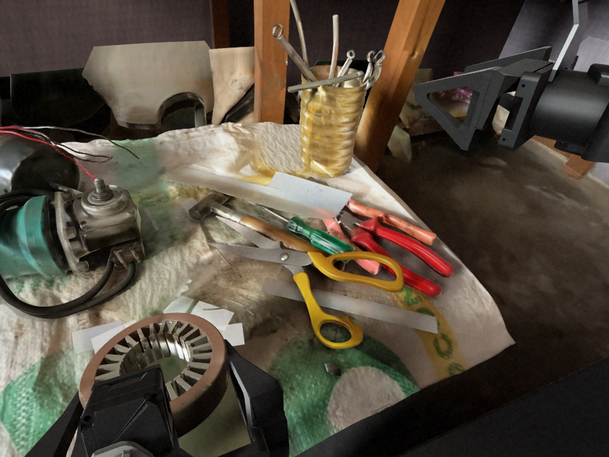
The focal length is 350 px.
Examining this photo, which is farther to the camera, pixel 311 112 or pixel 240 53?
pixel 240 53

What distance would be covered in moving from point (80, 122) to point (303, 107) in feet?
2.98

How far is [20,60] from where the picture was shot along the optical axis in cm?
91.3

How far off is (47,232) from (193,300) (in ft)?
0.50

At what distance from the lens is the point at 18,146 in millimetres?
377

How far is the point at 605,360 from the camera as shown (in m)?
0.43

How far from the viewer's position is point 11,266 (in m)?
0.33

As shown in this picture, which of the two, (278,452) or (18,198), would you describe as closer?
(278,452)

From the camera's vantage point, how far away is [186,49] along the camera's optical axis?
28.74 inches

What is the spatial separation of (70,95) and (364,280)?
0.75 meters

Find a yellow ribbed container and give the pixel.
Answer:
(318, 107)

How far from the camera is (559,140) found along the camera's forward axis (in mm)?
312

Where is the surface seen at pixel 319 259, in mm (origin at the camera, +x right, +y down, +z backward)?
(16, 34, -388)

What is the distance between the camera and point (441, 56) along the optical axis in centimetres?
139.5

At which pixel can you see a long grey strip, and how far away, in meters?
[339, 300], 0.383 meters

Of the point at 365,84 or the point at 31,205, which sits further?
the point at 365,84

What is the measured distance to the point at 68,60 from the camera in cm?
95.1

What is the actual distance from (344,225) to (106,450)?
0.37m

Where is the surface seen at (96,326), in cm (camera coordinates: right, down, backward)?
(-19.9, 9.4, -33.0)

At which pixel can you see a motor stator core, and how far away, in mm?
(177, 339), 252 mm

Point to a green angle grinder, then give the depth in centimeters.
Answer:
(40,238), 32.7 centimeters
